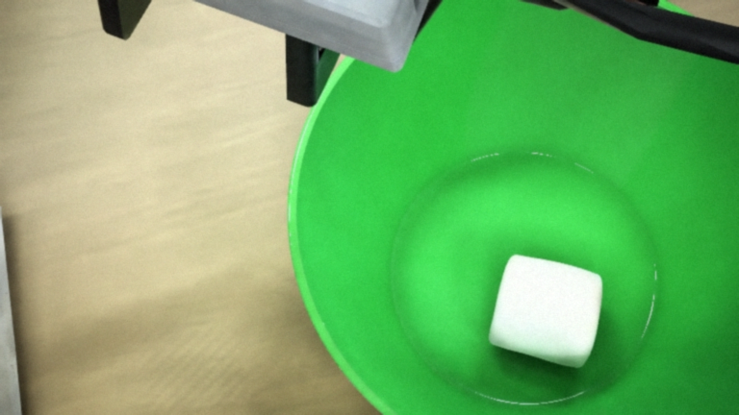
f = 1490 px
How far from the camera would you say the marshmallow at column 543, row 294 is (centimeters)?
46.3 cm.
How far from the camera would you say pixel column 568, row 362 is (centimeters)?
46.7 cm.
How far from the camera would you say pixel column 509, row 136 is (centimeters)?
50.2 cm.
